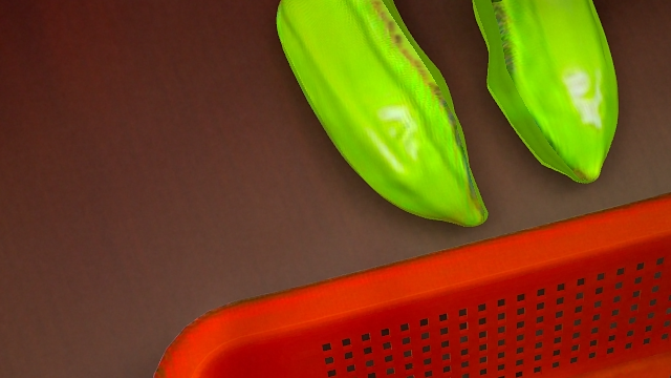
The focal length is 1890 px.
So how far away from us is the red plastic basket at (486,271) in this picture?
68.6 centimeters

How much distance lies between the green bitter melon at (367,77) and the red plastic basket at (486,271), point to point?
12.0 centimeters

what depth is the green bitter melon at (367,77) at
77.0 centimeters

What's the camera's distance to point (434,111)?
77.1 centimeters

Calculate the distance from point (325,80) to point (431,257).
12.2 centimeters

